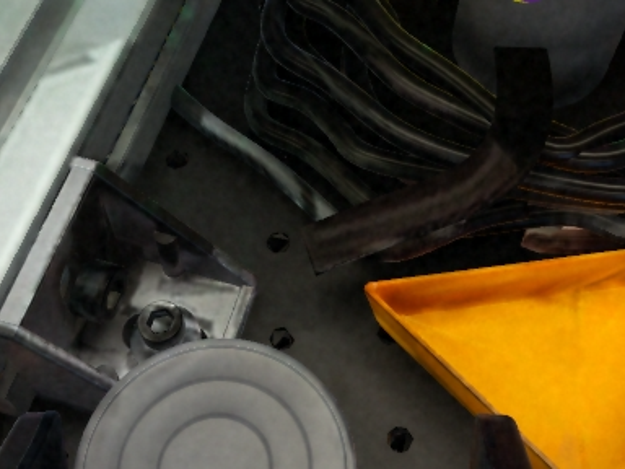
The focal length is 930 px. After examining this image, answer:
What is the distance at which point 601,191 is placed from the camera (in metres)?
0.197

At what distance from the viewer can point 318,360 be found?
0.214m

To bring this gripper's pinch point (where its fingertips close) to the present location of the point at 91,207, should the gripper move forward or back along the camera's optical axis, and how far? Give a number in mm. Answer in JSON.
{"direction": "forward", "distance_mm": 35}

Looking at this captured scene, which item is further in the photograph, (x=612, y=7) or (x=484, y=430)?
(x=612, y=7)

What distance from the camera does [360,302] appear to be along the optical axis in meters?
0.221

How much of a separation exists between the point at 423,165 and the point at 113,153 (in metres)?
0.074

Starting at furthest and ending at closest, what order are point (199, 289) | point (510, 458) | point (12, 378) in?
point (199, 289) > point (12, 378) > point (510, 458)

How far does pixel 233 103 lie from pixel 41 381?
0.091m

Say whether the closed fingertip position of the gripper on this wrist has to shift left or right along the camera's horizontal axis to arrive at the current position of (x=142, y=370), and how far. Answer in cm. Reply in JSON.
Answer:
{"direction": "left", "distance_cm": 2.0}

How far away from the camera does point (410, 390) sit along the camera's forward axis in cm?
21.1

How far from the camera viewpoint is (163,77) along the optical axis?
0.766ft

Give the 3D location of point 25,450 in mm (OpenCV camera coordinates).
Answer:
(-43, 32, 139)

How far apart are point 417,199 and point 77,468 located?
9.1 cm

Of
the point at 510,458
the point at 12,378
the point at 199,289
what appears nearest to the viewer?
the point at 510,458

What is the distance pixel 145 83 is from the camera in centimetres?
23.9

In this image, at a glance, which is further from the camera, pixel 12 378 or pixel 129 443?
pixel 12 378

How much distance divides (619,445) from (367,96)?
95 mm

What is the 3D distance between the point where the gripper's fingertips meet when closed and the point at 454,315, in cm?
6.8

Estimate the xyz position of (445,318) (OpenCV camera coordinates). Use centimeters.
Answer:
(3.1, 1.9, 21.4)

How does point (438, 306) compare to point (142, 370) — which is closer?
point (142, 370)

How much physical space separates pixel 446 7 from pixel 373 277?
0.093m

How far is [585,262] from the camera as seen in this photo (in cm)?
20.8

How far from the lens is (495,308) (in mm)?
215

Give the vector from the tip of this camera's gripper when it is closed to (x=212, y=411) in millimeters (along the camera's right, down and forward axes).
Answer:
(-9, -8, -16)

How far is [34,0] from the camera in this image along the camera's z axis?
0.698 ft

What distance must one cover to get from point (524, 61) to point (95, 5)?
9.8 centimetres

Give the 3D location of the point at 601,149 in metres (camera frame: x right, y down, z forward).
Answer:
(0.061, -0.018, 0.194)
